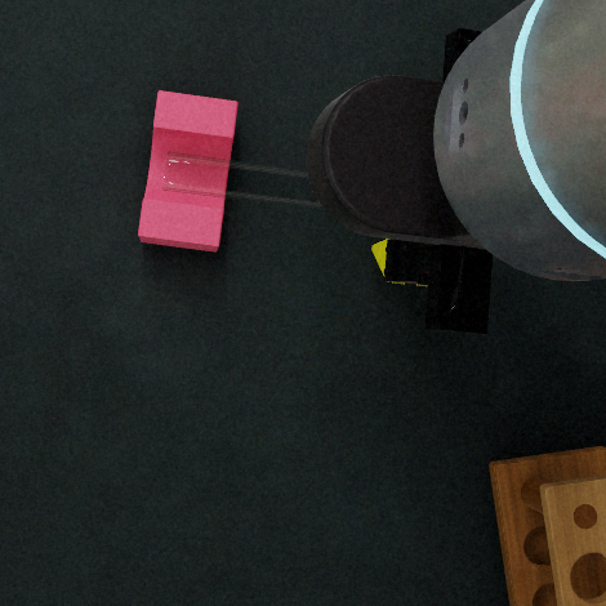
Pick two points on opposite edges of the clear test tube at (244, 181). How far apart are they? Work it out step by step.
True span ≈ 2.0 cm
Edge pixels: (242, 199), (247, 162)
Span in pixels = √((247 − 242)² + (199 − 162)²) = 37 px
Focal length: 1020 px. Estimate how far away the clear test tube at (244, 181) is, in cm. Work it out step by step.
Distance = focal length × true span ÷ span in pixels = 1020 × 2.0 ÷ 37 = 55.1 cm
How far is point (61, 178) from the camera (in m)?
0.565
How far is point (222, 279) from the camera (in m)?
0.565
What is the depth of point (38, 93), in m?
0.569
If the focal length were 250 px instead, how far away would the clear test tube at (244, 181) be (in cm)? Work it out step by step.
Distance = focal length × true span ÷ span in pixels = 250 × 2.0 ÷ 37 = 13.5 cm
